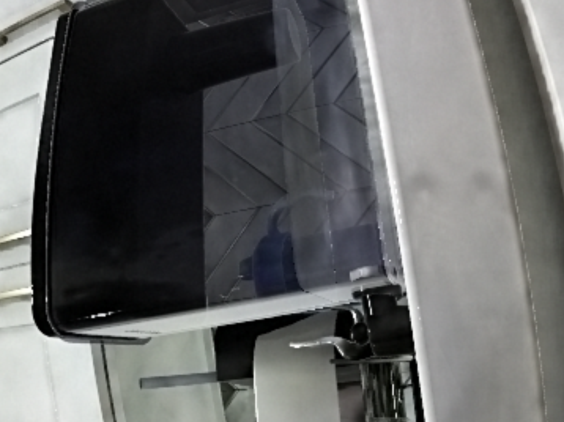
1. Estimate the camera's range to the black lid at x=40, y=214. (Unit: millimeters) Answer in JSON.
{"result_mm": 344}
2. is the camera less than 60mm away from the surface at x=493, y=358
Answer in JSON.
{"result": false}
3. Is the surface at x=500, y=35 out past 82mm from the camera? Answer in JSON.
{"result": true}
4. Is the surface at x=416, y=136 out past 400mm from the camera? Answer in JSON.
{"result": false}
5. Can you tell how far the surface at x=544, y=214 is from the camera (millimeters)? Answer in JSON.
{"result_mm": 174}
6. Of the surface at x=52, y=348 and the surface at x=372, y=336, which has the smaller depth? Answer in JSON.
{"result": "surface at x=372, y=336"}
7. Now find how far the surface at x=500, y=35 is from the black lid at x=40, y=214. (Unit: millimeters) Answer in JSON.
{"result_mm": 314}
